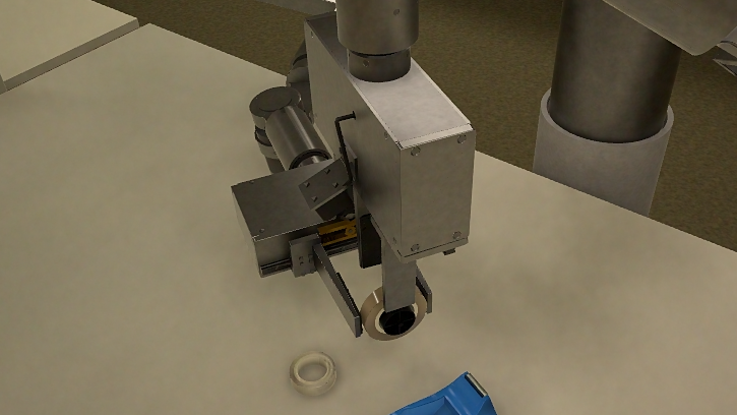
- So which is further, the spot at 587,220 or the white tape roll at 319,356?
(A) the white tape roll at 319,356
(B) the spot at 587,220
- B
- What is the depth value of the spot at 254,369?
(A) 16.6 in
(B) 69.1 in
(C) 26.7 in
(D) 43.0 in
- C
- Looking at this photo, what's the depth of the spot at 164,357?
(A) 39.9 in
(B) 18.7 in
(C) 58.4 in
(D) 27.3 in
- D
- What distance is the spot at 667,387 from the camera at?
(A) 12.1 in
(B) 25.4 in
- B
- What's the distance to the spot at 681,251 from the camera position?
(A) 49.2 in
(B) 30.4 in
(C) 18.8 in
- B
